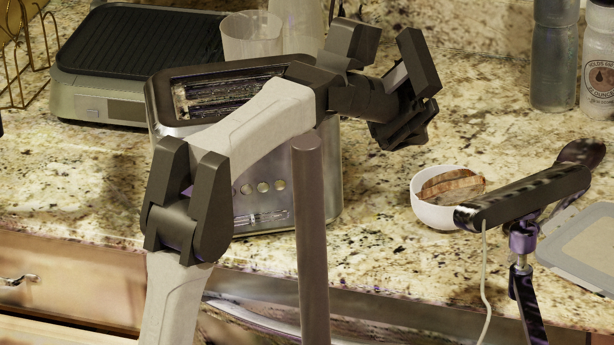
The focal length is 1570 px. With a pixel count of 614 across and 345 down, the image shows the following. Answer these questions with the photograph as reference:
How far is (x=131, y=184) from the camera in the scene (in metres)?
2.362

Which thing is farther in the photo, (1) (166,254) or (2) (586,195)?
(2) (586,195)

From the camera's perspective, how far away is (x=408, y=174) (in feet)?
7.706

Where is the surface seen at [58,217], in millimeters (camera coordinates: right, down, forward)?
(-364, 66, 2299)

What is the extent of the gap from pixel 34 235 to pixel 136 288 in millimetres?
170

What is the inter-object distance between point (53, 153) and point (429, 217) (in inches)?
24.63

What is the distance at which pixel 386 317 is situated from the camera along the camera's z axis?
220.9cm

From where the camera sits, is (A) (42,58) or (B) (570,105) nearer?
(B) (570,105)

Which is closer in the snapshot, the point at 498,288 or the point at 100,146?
the point at 498,288

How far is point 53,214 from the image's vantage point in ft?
7.567

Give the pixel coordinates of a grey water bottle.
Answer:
[551, 68]

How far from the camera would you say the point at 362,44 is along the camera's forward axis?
6.429 feet

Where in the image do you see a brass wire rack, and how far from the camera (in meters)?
[26,33], 2.611 meters

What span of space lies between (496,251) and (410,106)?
0.947 ft

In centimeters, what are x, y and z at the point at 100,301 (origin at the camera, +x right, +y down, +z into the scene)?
(-31.3, 19.5, 237.7)

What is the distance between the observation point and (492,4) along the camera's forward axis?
2.574 metres

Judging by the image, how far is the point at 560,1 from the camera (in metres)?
2.353

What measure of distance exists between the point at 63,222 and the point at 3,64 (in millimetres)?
496

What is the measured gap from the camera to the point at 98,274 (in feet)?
7.698
